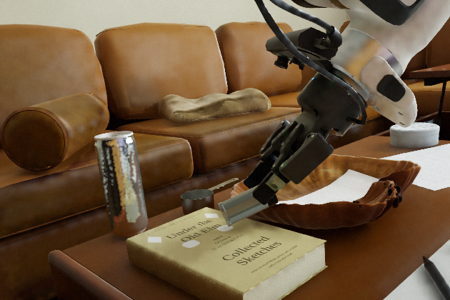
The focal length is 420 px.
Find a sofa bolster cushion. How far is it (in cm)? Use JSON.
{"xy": [56, 138], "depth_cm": 98.5}
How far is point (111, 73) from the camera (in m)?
1.659
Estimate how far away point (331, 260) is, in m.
0.486
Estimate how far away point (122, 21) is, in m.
2.095
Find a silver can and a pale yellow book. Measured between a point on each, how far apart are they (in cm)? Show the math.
Silver can: at (113, 168), depth ~ 57.8 cm
Pale yellow book: at (245, 266), depth ~ 42.2 cm
Offset across the image ~ 20.4 cm
Depth offset = 57.8 - 42.2 = 15.6 cm
Total distance = sqrt(offset across the image**2 + depth offset**2) = sqrt(20.4**2 + 15.6**2) = 25.7 cm
